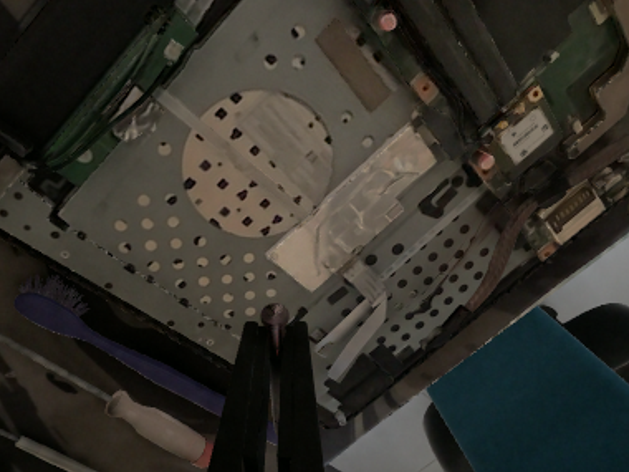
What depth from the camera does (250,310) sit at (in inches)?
7.66

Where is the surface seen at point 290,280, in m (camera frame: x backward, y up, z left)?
(-0.192, -0.021, 0.011)

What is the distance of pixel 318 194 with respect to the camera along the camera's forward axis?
0.176m

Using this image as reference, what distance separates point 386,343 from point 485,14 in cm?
15.7

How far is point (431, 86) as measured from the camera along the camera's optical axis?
161 mm

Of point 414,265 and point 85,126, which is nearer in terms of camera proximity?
point 85,126

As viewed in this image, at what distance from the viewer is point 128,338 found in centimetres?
20.3

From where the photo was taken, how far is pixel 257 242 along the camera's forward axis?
179 mm

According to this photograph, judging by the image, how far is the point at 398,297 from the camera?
0.698ft

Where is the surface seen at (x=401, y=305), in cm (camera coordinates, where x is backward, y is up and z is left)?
(-21.6, -3.5, -4.4)

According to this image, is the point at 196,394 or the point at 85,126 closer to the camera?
the point at 85,126

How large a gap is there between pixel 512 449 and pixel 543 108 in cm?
29.4

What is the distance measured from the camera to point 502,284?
0.227m

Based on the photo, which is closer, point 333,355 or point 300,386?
point 300,386

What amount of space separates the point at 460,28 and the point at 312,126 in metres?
0.062

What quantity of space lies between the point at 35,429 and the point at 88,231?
131 millimetres

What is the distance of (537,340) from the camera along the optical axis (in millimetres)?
392
